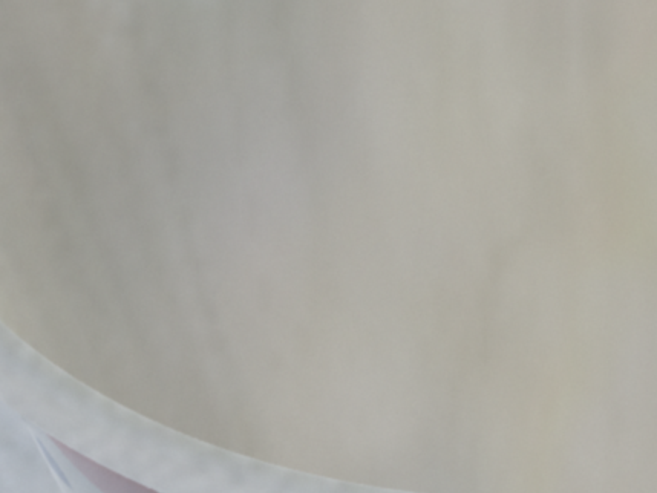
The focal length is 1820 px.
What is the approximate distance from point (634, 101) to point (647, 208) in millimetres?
13

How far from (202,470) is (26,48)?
56 millimetres

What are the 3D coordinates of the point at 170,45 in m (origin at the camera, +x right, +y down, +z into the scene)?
(-0.013, -0.017, 0.152)

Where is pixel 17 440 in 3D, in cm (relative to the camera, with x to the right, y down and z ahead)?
(-3.8, 2.4, 22.8)

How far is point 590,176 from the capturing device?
0.177m

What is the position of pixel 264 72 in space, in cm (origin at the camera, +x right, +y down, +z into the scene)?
(-0.6, -1.5, 16.1)

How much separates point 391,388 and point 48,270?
0.058m

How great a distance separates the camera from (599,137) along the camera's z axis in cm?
17.3

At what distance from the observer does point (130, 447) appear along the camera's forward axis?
0.091m

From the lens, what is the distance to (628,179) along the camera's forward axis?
0.577 feet

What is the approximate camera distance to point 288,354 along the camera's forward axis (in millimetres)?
179

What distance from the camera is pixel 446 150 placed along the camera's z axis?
17.4 cm

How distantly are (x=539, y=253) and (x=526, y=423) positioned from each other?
2.4 cm

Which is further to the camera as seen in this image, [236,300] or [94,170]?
[236,300]

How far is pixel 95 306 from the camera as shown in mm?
150

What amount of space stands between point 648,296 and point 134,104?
6.1 centimetres

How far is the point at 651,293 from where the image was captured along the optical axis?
184mm

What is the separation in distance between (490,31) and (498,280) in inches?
1.19

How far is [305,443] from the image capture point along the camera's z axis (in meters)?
0.187
